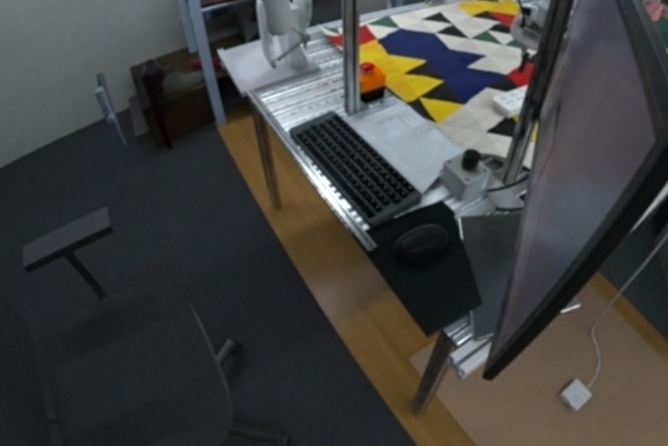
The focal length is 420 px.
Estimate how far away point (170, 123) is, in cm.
197.8
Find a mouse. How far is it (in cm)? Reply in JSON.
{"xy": [415, 244], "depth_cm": 72.3}
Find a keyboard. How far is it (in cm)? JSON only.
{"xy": [369, 192], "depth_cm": 83.9}
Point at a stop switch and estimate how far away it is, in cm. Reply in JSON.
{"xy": [462, 181], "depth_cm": 82.1}
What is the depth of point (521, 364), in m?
1.34
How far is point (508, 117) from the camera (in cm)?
107.1
